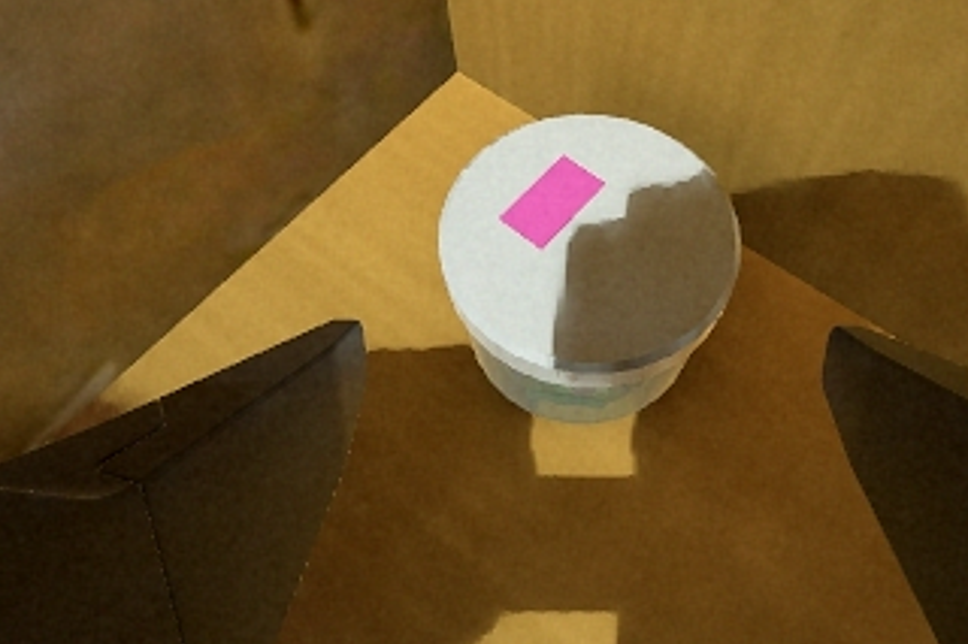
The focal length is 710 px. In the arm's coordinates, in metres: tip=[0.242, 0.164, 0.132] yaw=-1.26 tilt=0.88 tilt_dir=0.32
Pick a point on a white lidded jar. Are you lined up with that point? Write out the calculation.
White lidded jar: pixel (561, 291)
Where the gripper would land if it went straight down: (580, 447)
Error right in the image: about -0.005 m
Error up in the image: about 0.018 m
Image right, in the arm's axes = (cos(yaw), sin(yaw)) = (cos(-1.26), sin(-1.26)) = (0.306, -0.952)
Image up, in the arm's axes = (-sin(yaw), cos(yaw)) = (0.952, 0.306)
Move = error right * image right + error up * image up = -0.005 * (0.306, -0.952) + 0.018 * (0.952, 0.306) = (0.016, 0.010) m
Target = tip + move = (0.242, 0.164) + (0.016, 0.010) = (0.258, 0.174) m
Distance to move = sqrt(0.016^2 + 0.010^2) = 0.019 m
Lined up (within 0.02 m)? 0.019 < 0.02, so yes
